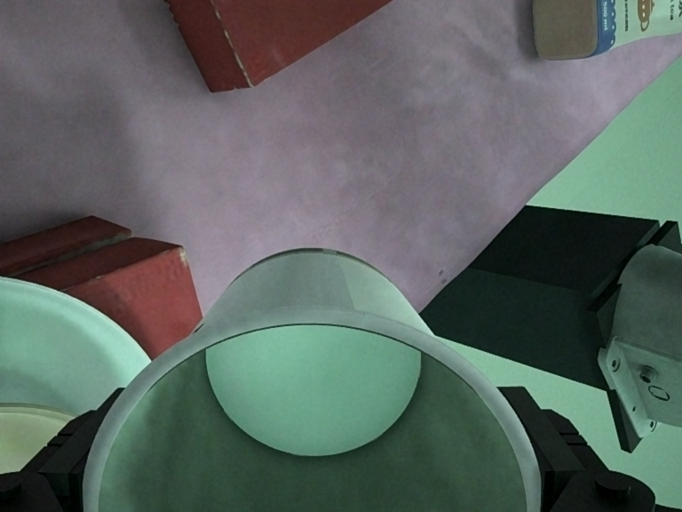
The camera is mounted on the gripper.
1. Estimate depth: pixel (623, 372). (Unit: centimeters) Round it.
74 cm
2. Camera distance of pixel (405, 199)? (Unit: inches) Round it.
21 in
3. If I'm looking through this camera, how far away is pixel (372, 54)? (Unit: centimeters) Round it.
48 cm
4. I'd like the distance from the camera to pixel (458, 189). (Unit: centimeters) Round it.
56 cm
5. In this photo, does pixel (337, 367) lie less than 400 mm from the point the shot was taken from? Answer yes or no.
yes
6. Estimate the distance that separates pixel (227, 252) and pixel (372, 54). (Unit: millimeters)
171 mm
